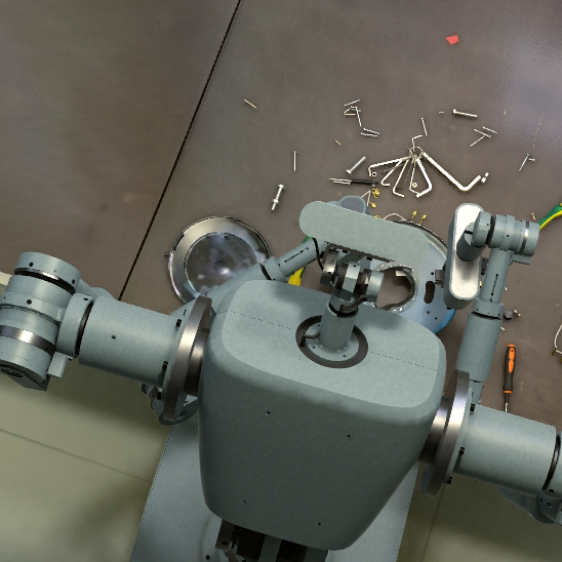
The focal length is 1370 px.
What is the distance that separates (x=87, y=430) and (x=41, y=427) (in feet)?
0.341

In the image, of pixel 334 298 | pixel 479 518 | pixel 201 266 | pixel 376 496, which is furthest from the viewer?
pixel 479 518

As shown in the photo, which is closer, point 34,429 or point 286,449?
point 286,449

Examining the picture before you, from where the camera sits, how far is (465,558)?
3.037m

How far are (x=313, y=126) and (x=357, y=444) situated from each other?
1115 millimetres

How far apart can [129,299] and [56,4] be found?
24.42 inches

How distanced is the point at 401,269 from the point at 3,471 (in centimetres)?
107.9

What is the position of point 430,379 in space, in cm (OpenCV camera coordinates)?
(18.3, 12.1, 167.5)

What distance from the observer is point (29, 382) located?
1.768 metres

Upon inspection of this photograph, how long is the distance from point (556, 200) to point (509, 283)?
19.2cm

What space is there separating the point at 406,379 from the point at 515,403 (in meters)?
0.917

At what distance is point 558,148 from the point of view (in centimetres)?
266.4

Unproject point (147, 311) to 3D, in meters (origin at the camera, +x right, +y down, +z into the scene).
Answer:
(-0.172, 0.039, 1.758)

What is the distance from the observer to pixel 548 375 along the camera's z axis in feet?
8.366

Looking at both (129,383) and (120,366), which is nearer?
(120,366)

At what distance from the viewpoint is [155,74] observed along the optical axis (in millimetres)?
2677

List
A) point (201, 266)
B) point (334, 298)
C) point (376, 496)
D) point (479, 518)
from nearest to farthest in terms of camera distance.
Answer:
point (334, 298) → point (376, 496) → point (201, 266) → point (479, 518)

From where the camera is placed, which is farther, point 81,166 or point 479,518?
point 479,518

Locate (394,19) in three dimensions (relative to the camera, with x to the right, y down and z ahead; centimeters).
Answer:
(22.5, -51.7, 271.9)

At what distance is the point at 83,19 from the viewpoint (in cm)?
269.9

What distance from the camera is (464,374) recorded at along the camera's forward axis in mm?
1730

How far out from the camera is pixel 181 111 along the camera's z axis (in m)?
2.660

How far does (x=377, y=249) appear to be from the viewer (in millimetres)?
1598
